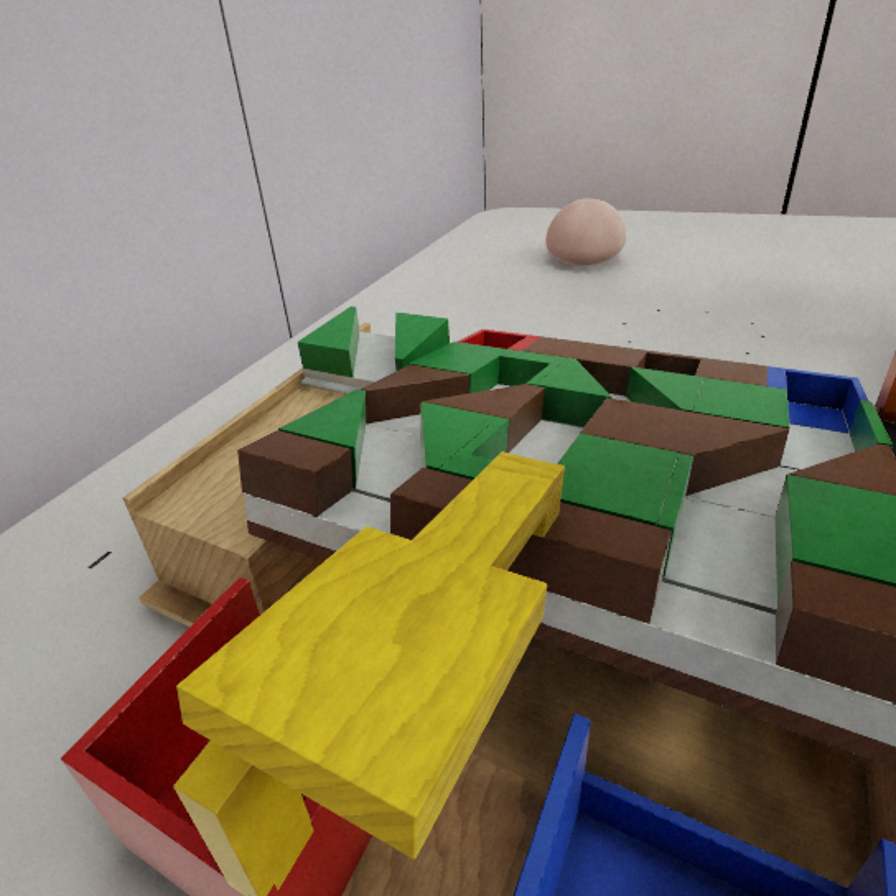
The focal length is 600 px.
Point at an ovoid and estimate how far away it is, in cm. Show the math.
Position in the image: (587, 236)
Endpoints: (547, 232), (625, 232)
Apparent span = 625 - 547 = 78 px
Real span ≈ 6.6 cm
Depth = focal length × real span / apparent span = 600 × 6.6 / 78 = 50.8 cm
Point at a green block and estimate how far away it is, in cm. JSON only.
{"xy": [882, 522], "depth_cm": 14.5}
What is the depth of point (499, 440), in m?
0.201
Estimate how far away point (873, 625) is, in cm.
11.1
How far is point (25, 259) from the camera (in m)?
0.299
